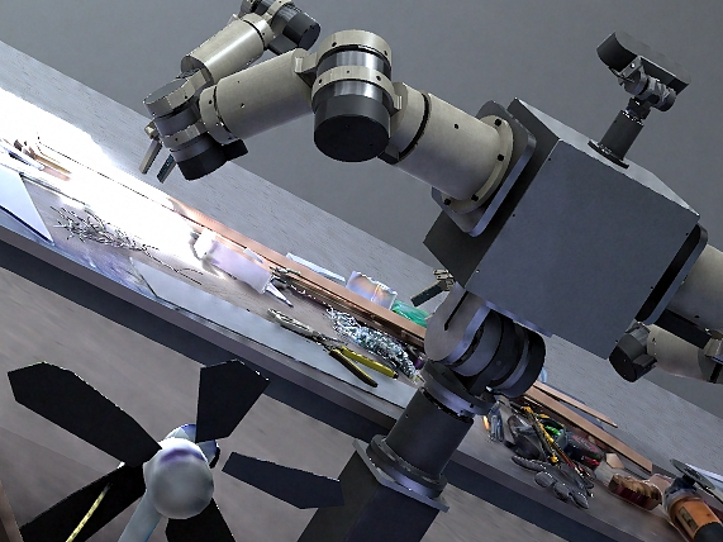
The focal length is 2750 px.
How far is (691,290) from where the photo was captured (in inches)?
166.77

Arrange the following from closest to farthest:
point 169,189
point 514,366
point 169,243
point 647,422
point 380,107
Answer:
point 380,107
point 514,366
point 169,243
point 169,189
point 647,422

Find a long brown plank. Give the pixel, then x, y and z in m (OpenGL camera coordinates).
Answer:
(419, 329), at (0.102, -0.103, -4.815)

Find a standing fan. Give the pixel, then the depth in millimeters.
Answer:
(171, 469), 3221 millimeters

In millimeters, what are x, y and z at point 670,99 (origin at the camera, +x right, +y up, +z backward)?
(464, 258, -4131)

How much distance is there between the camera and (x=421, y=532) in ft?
13.94

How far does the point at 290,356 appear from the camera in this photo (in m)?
4.30

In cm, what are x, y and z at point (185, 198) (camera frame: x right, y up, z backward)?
(-31.3, 12.9, -489.9)

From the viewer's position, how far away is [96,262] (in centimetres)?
415.0

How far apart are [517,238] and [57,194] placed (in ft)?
2.60

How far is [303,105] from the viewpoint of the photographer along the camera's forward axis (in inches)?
158.35

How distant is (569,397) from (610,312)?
859mm

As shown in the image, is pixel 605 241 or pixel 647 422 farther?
pixel 647 422

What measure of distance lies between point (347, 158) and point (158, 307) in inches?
15.90

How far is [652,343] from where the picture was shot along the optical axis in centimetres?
455.7

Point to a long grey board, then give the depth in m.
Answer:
[189, 296], 4.267 m

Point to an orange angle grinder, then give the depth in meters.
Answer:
(690, 508), 4.732 meters

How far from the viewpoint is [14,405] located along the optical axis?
19.330 feet

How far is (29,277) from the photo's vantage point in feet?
13.41

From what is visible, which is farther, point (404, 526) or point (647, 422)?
point (647, 422)

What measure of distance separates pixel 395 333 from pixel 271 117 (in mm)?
842
